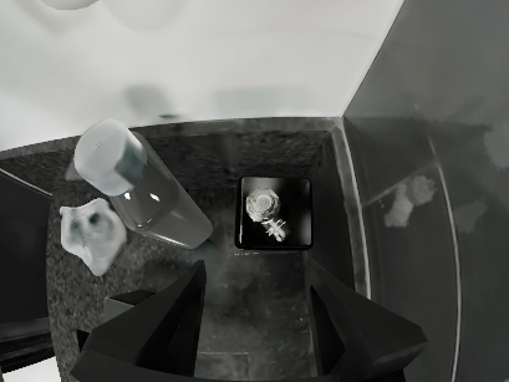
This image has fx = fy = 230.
What's the remaining forward stroke to the mouthwash bottle at (178,212)? [centimetres]
=> 4.7 cm.
Checking alignment with the mouthwash bottle at (178,212): does the arm go left or right?
=> Left.
Is the point at (125,128) beyond where the jaws end up after a 1 cm advance along their pointing direction?
=> Yep.
Estimate the distance between the fingertips and the point at (285,184). [centimetres]
=> 11.6 cm.
Is my end effector aligned on the point at (125,128) inside 4 cm?
=> Nope.
Say whether the point at (107,254) is left of the gripper.
=> Yep.
How far above or below the gripper's pointing line is the mouthwash bottle at (178,212) in the wrist camera image? [centimetres]
=> Up: 0.7 cm.
Tool tip moves 7 cm along its heading. Still short of the point at (107,254) afterwards?
=> Yep.
